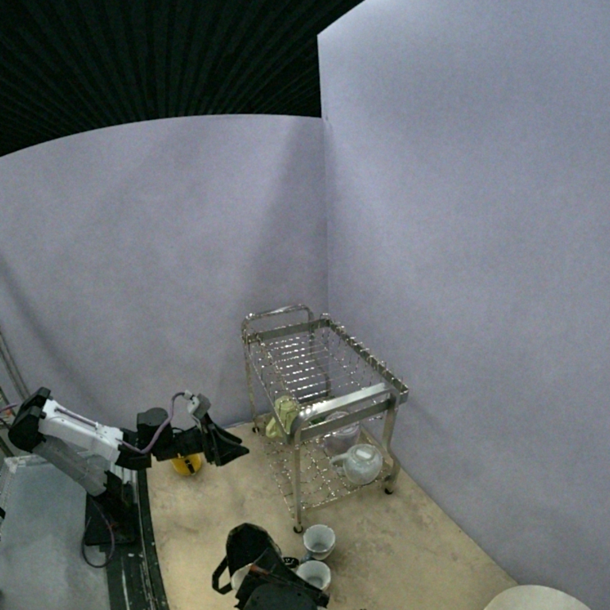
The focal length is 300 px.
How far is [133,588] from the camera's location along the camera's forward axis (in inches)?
14.99

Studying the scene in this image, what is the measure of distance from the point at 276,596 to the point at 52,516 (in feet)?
2.854

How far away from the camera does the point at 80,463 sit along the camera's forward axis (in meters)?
0.470

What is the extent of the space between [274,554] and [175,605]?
391 millimetres

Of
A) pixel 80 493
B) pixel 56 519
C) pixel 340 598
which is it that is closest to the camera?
pixel 340 598

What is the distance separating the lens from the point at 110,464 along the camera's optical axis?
727mm

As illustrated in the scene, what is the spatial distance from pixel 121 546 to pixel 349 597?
0.559m

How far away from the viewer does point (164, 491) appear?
67.1cm

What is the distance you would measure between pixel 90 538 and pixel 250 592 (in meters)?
0.614

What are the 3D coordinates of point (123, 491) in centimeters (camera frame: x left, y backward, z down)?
(51.4, -62.8, 52.7)

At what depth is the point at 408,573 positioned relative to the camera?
0.454m

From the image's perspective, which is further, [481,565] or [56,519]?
[56,519]

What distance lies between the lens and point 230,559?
1.016ft

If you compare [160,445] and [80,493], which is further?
[80,493]

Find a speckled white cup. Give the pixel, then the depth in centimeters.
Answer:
(367, 456), 65.5 centimeters

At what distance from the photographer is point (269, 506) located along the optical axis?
25.85 inches

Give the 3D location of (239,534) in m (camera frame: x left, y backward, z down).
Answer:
(0.099, -0.355, 0.346)

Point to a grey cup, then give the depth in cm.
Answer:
(314, 543), 54.7 cm

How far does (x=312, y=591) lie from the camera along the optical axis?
0.234 m
